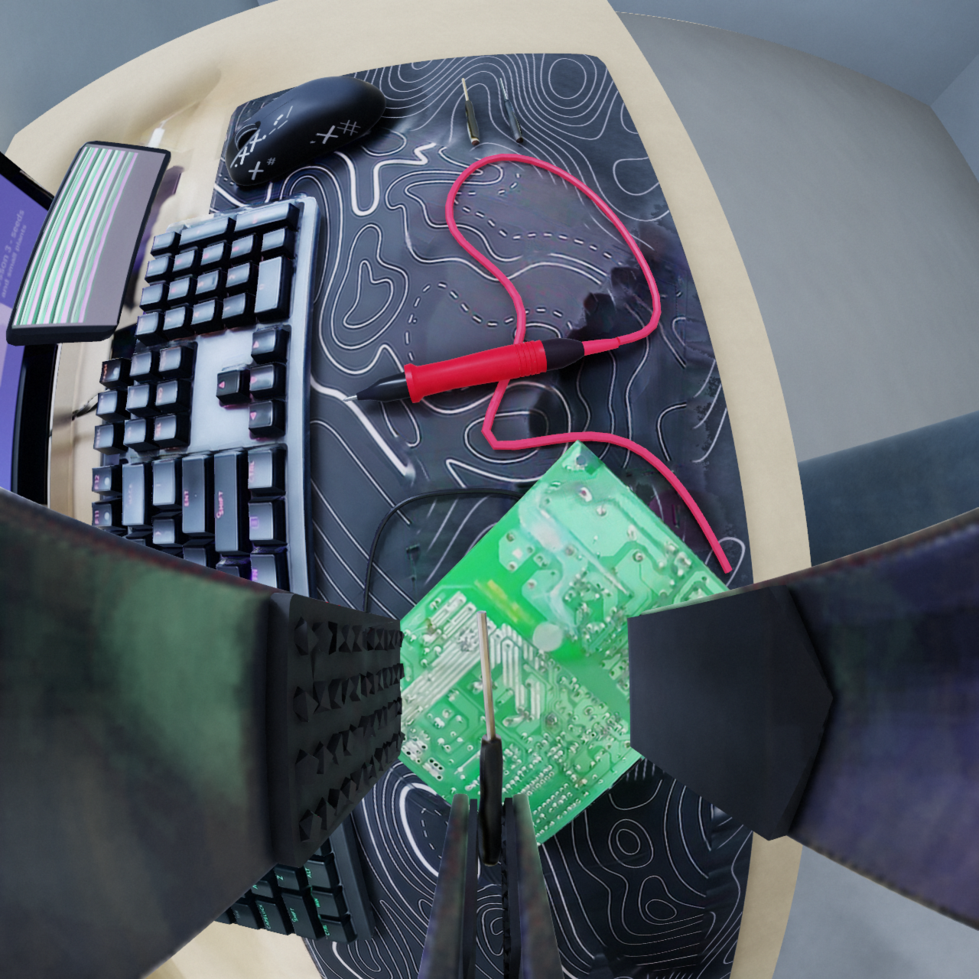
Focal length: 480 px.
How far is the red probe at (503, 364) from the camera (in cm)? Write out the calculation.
Actual size ≈ 13.2 cm
Edge pixels: (356, 394), (617, 342)
Size in the image = sqrt((617 - 356)^2 + (394 - 342)^2) = 266 px
Depth = focal length * actual size / size in the image = 480 * 13.2 / 266 = 23.8 cm
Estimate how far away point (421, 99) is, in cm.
25.9
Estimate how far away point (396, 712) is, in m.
0.071
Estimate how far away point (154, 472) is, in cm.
20.4
